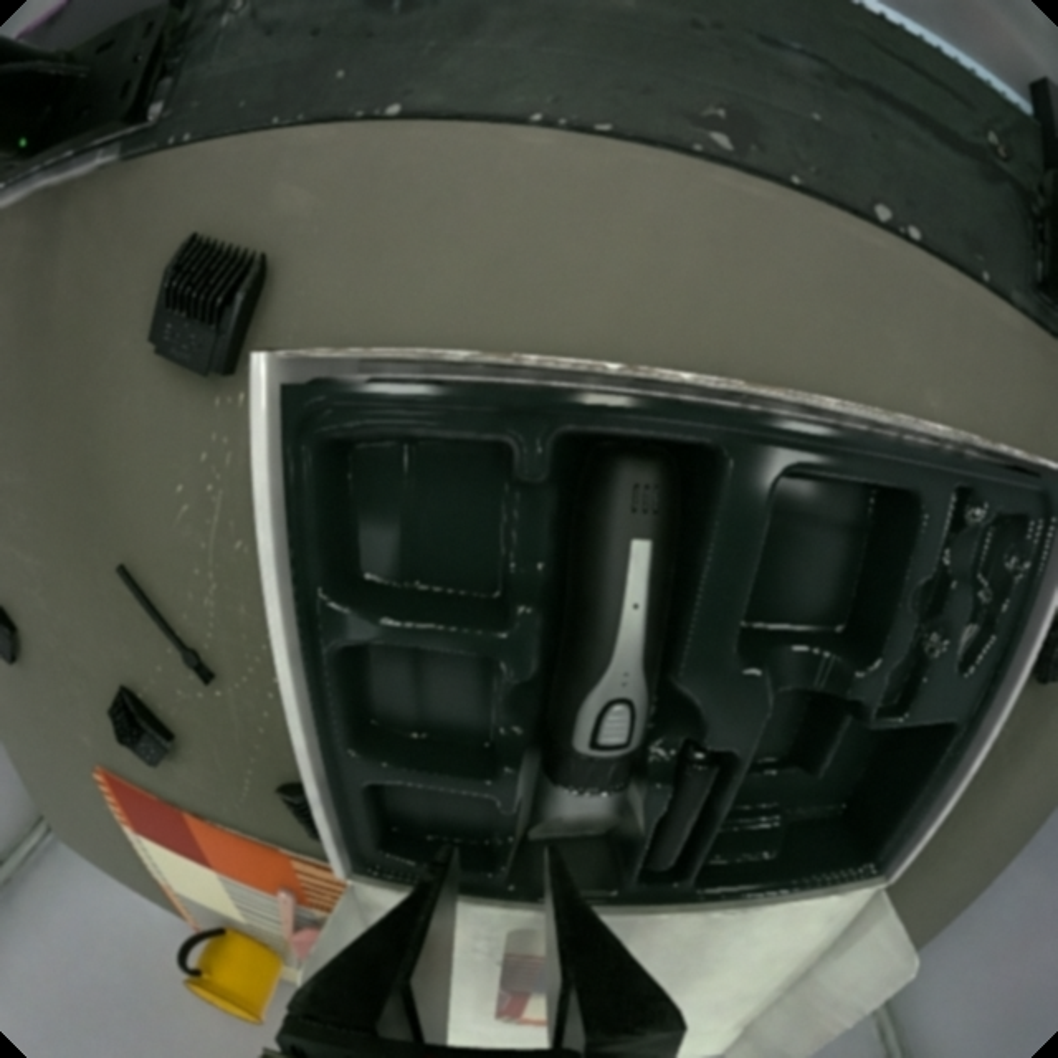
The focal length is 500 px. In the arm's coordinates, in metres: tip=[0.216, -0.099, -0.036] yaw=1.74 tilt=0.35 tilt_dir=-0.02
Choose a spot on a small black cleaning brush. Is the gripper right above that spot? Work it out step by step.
Small black cleaning brush: at (194, 662)
Spot straight below the gripper: (512, 799)
Gap right in the picture ~ -0.170 m
Gap up in the picture ~ 0.019 m
Picture right, in the arm's axes = (cos(yaw), sin(yaw)) = (cos(1.74), sin(1.74)) = (-0.168, 0.986)
Picture up, in the arm's axes = (-sin(yaw), cos(yaw)) = (-0.986, -0.168)
Move = gap right * picture right + gap up * picture up = -0.170 * (-0.168, 0.986) + 0.019 * (-0.986, -0.168) = (0.010, -0.171) m
Goal = tip + move = (0.216, -0.099) + (0.010, -0.171) = (0.226, -0.270) m
Distance to move = sqrt(0.010**2 + (-0.171)**2) = 0.171 m
Lined up (within 0.02 m)? 0.171 >= 0.02, so no
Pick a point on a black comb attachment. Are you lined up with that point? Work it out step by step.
Black comb attachment: at (219, 285)
Spot straight below the gripper: (512, 799)
Gap right in the picture ~ -0.111 m
Gap up in the picture ~ 0.191 m
Picture right, in the arm's axes = (cos(yaw), sin(yaw)) = (cos(1.74), sin(1.74)) = (-0.168, 0.986)
Picture up, in the arm's axes = (-sin(yaw), cos(yaw)) = (-0.986, -0.168)
Move = gap right * picture right + gap up * picture up = -0.111 * (-0.168, 0.986) + 0.191 * (-0.986, -0.168) = (-0.170, -0.142) m
Goal = tip + move = (0.216, -0.099) + (-0.170, -0.142) = (0.046, -0.241) m
Distance to move = sqrt((-0.170)**2 + (-0.142)**2) = 0.222 m
Lined up (within 0.02 m)? 0.222 >= 0.02, so no
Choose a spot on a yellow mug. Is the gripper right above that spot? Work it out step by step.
Yellow mug: at (235, 981)
Spot straight below the gripper: (512, 799)
Gap right in the picture ~ -0.271 m
Gap up in the picture ~ -0.343 m
Picture right, in the arm's axes = (cos(yaw), sin(yaw)) = (cos(1.74), sin(1.74)) = (-0.168, 0.986)
Picture up, in the arm's axes = (-sin(yaw), cos(yaw)) = (-0.986, -0.168)
Move = gap right * picture right + gap up * picture up = -0.271 * (-0.168, 0.986) + (-0.343) * (-0.986, -0.168) = (0.384, -0.210) m
Goal = tip + move = (0.216, -0.099) + (0.384, -0.210) = (0.600, -0.309) m
Distance to move = sqrt(0.384**2 + (-0.210)**2) = 0.438 m
Lined up (within 0.02 m)? 0.438 >= 0.02, so no
